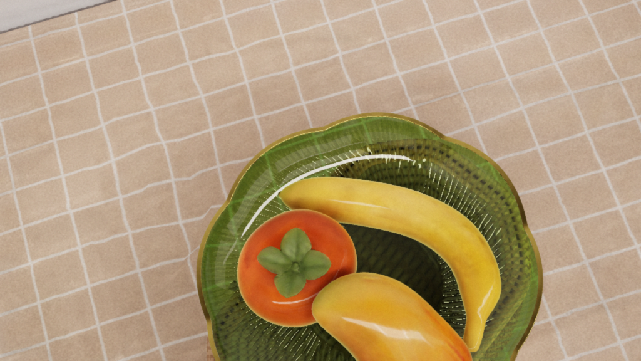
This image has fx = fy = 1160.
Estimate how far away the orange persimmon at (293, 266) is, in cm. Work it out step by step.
Actual span ≈ 8.6 cm
Edge pixels: (256, 314), (331, 218)
Apparent span = √((331 - 256)² + (314 - 218)²) = 122 px
Depth = focal length × actual span / apparent span = 1160 × 8.6 / 122 = 81.8 cm
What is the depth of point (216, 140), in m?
1.097
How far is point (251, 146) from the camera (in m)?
1.091
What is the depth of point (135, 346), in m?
1.023
